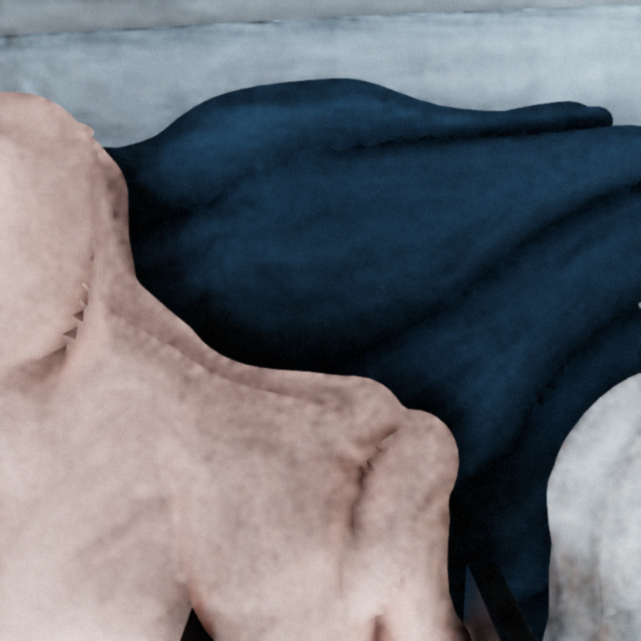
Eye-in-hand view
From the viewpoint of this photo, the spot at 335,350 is 13.3 centimeters away.
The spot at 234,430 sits 9.3 centimeters from the camera.
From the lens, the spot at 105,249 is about 11.1 centimeters away.
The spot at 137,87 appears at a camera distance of 16.2 centimeters.
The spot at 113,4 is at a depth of 14.2 centimeters.
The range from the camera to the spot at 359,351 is 13.5 centimeters.
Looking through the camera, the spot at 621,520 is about 8.5 centimeters away.
